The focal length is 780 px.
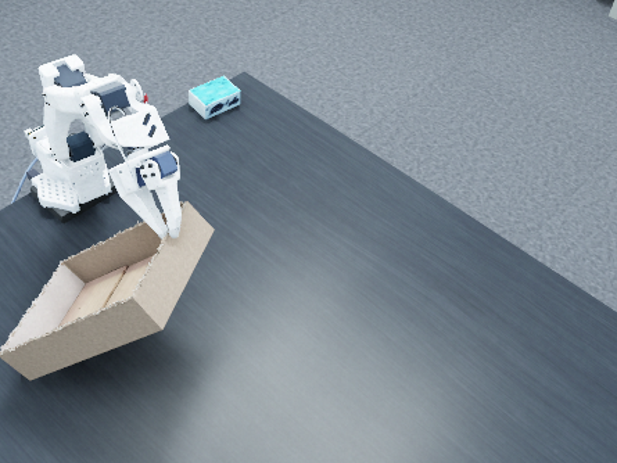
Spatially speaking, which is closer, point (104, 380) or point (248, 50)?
point (104, 380)

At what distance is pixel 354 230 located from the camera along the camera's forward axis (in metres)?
1.164

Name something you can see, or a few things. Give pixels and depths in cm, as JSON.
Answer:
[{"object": "brown cardboard box", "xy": [97, 302], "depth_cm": 96.5}, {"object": "cyan block", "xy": [218, 89], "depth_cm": 131.0}]

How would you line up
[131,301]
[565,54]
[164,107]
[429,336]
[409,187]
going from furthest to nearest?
[565,54] → [164,107] → [409,187] → [429,336] → [131,301]

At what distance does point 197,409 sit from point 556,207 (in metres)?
1.200

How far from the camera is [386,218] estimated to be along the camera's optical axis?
46.68 inches

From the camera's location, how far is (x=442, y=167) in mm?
1927

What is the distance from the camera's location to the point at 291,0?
2.358 metres

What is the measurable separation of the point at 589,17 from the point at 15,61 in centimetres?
170.3

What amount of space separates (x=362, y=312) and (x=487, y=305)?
0.588 ft

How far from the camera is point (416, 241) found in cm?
115.8

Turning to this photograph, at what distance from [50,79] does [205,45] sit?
127.9 centimetres

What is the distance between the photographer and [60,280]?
1014 mm

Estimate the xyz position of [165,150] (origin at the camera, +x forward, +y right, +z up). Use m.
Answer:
(0.853, -0.155, 0.088)

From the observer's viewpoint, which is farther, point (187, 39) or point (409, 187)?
point (187, 39)

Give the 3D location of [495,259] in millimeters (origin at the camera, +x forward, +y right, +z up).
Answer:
(1146, 278, -42)

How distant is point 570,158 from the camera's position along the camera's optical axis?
6.501ft

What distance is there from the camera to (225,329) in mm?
1034
